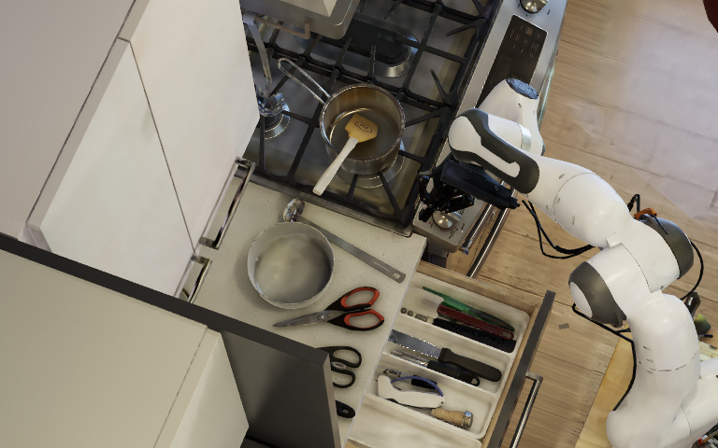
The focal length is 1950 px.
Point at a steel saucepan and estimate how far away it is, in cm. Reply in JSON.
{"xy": [367, 160], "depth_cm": 386.8}
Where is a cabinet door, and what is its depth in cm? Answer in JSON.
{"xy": [191, 86], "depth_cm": 299.6}
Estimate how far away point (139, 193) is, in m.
2.928
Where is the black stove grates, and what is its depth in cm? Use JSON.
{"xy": [409, 208], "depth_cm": 394.2}
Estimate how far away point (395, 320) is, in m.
4.052
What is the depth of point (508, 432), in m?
4.747
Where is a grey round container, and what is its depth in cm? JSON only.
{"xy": [282, 268], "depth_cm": 394.0}
